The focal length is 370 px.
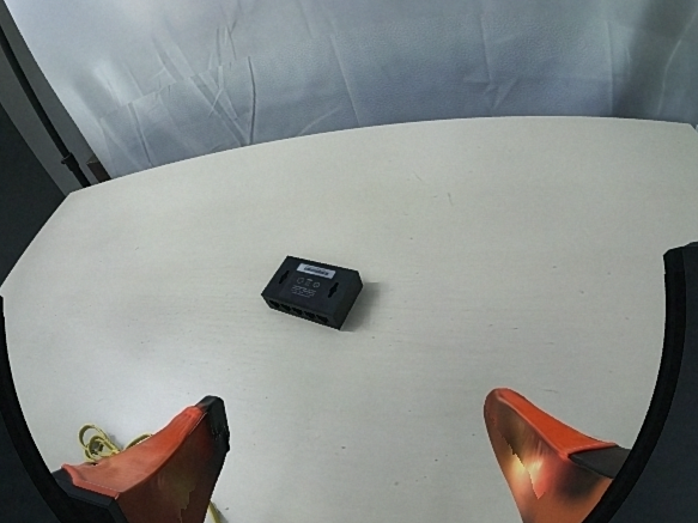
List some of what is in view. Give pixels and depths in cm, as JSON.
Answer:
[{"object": "black network box", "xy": [320, 300], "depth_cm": 32.7}, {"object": "yellow cord", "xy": [108, 442], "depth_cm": 27.2}]

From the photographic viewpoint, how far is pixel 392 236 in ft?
1.28

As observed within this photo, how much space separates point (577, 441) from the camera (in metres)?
0.08

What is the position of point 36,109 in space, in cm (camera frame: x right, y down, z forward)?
(-82.2, -40.6, 67.4)

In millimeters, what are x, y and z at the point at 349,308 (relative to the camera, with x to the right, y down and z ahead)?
(0, 43, 337)

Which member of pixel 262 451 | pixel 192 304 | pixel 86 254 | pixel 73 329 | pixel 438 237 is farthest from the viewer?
pixel 86 254

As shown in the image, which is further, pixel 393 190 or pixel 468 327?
pixel 393 190

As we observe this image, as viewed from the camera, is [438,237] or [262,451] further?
[438,237]

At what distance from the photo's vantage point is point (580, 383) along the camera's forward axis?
0.24 m

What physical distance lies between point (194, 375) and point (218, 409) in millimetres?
247

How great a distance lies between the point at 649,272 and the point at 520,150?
0.772 ft

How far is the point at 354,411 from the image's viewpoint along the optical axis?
274 mm

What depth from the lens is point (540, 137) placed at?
450 millimetres

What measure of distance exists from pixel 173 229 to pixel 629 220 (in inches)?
23.69

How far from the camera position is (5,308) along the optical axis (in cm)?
53.7

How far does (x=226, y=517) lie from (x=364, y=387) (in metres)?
0.16

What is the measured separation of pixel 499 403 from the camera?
11.9 cm

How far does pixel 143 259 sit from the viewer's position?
487mm
